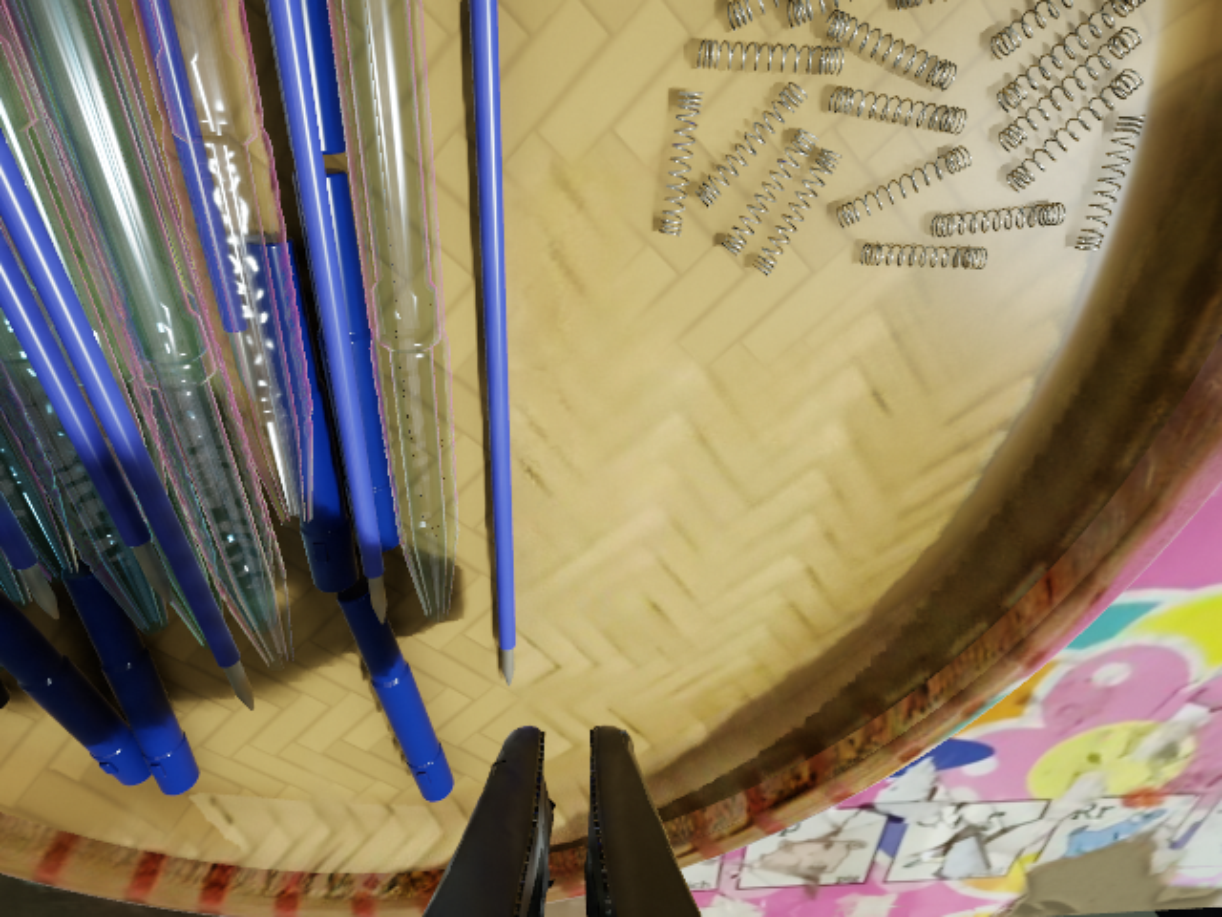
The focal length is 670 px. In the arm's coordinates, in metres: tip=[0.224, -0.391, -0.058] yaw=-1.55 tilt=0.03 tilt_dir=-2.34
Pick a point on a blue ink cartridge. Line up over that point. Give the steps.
Blue ink cartridge: pixel (499, 405)
Where the gripper would land: (567, 598)
Error right in the picture ≈ -0.010 m
Error up in the picture ≈ 0.041 m
Picture right, in the arm's axes = (cos(yaw), sin(yaw)) = (cos(-1.55), sin(-1.55)) = (0.021, -1.000)
Picture up, in the arm's axes = (-sin(yaw), cos(yaw)) = (1.000, 0.021)
Move = error right · picture right + error up · picture up = -0.010 · (0.021, -1.000) + 0.041 · (1.000, 0.021) = (0.041, 0.011) m
Target = tip + move = (0.224, -0.391) + (0.041, 0.011) = (0.265, -0.380) m
Length of the move = √(0.041² + 0.011²) = 0.042 m
Lined up already (within 0.02 m)? 0.042 ≥ 0.02, so no
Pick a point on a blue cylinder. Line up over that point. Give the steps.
Blue cylinder: pixel (100, 623)
Where the gripper would land: (567, 598)
Error right in the picture ≈ -0.078 m
Error up in the picture ≈ 0.001 m
Picture right, in the arm's axes = (cos(yaw), sin(yaw)) = (cos(-1.55), sin(-1.55)) = (0.021, -1.000)
Picture up, in the arm's axes = (-sin(yaw), cos(yaw)) = (1.000, 0.021)
Move = error right · picture right + error up · picture up = -0.078 · (0.021, -1.000) + 0.001 · (1.000, 0.021) = (-0.001, 0.078) m
Target = tip + move = (0.224, -0.391) + (-0.001, 0.078) = (0.223, -0.313) m
Length of the move = √((-0.001)² + 0.078²) = 0.078 m
Lined up already (within 0.02 m)? 0.078 ≥ 0.02, so no
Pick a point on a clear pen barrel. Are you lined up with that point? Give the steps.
Clear pen barrel: pixel (144, 241)
Where the gripper would land: (567, 598)
Error right in the picture ≈ -0.047 m
Error up in the picture ≈ 0.067 m
Picture right, in the arm's axes = (cos(yaw), sin(yaw)) = (cos(-1.55), sin(-1.55)) = (0.021, -1.000)
Picture up, in the arm's axes = (-sin(yaw), cos(yaw)) = (1.000, 0.021)
Move = error right · picture right + error up · picture up = -0.047 · (0.021, -1.000) + 0.067 · (1.000, 0.021) = (0.066, 0.048) m
Target = tip + move = (0.224, -0.391) + (0.066, 0.048) = (0.290, -0.343) m
Length of the move = √(0.066² + 0.048²) = 0.082 m
Lined up (within 0.02 m)? 0.082 ≥ 0.02, so no
